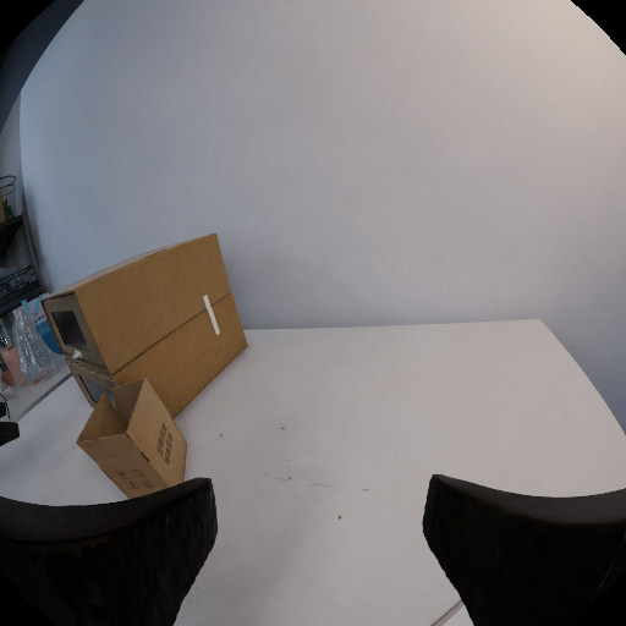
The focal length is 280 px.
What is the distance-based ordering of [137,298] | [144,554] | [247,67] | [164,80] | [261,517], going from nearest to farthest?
[144,554], [261,517], [137,298], [247,67], [164,80]

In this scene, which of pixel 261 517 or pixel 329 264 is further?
pixel 329 264

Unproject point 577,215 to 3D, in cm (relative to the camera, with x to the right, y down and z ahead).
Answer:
(59.9, -22.0, 40.1)

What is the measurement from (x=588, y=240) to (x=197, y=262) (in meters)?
0.88

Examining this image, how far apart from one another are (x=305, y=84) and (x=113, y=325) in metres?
0.60

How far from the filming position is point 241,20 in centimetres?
40.5

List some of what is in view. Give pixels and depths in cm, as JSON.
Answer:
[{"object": "brown cardboard box", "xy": [106, 335], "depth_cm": 33.3}, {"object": "pink flask", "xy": [10, 350], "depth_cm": 59.9}, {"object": "clear bag", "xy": [27, 339], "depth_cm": 65.5}]

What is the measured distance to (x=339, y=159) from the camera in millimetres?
528

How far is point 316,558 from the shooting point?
20.7 centimetres

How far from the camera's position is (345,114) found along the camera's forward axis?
0.48 m

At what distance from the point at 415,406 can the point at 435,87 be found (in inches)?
24.00

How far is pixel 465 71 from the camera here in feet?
1.18

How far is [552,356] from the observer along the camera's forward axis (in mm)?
393

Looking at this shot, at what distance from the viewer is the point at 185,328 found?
1.589 feet

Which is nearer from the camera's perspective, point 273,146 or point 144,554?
point 144,554

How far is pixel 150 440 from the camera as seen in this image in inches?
11.11

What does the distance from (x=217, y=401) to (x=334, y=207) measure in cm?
46.6

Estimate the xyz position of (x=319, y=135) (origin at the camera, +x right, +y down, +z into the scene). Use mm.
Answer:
(14, -381, 514)
